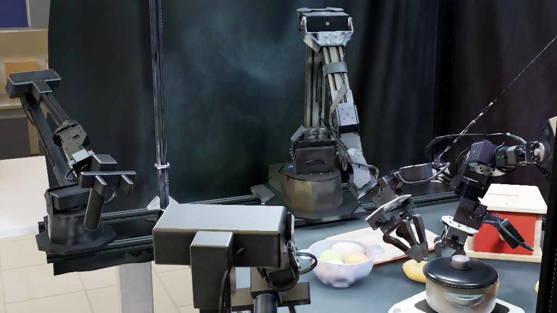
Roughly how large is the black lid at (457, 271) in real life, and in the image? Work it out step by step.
True span ≈ 11.3 cm
Edge pixels: (422, 271), (496, 271)
Apparent span = 496 - 422 = 74 px
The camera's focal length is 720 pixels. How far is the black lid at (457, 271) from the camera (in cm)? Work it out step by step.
Depth = focal length × true span / apparent span = 720 × 11.3 / 74 = 109.9 cm
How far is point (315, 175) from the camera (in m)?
1.593
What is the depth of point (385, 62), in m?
1.784
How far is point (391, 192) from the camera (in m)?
1.307
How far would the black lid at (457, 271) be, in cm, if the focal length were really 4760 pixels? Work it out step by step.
Depth = focal length × true span / apparent span = 4760 × 11.3 / 74 = 726.9 cm
